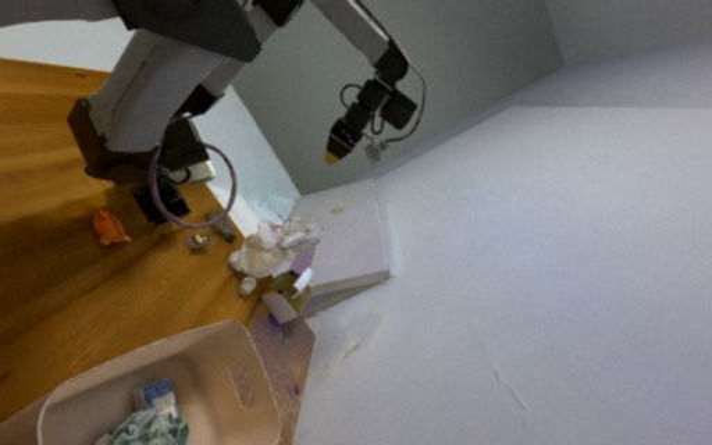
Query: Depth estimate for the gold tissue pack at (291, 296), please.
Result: 31.7 inches
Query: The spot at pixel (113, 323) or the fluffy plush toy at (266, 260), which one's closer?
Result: the spot at pixel (113, 323)
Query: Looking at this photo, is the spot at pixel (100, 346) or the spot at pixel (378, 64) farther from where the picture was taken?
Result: the spot at pixel (378, 64)
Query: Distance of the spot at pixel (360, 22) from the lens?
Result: 25.0 inches
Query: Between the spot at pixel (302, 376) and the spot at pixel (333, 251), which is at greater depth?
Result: the spot at pixel (333, 251)
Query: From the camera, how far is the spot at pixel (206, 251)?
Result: 27.2 inches
